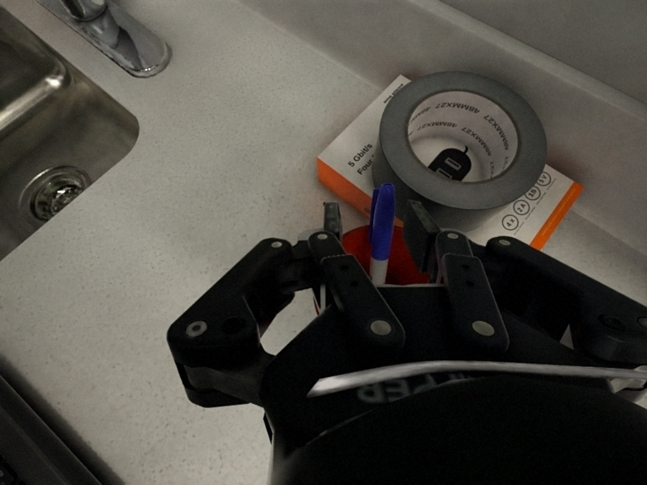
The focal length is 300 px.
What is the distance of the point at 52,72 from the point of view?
0.540 m

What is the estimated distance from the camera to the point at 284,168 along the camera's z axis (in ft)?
1.038

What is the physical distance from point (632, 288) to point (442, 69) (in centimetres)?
26.0

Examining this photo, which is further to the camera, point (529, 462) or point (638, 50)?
point (638, 50)

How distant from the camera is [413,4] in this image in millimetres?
249

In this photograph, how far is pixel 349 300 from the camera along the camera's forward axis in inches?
3.26

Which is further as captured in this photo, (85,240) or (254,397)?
(85,240)

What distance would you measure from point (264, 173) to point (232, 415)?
8.85 inches

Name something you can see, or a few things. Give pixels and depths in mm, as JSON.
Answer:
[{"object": "faucet", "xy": [113, 28], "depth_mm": 362}]

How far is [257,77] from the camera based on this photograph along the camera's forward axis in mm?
356

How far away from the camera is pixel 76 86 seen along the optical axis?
0.548m

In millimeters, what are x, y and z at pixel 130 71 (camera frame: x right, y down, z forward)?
(-228, -203, 355)

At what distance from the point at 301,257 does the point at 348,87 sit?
297mm

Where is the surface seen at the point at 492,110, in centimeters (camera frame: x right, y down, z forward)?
(12.7, -9.9, 22.6)

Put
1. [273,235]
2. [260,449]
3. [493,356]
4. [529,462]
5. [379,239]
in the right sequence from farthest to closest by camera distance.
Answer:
[273,235] > [260,449] > [379,239] > [493,356] > [529,462]

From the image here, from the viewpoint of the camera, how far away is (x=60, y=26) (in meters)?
0.392

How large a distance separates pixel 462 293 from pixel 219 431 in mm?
242

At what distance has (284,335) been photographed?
263 millimetres
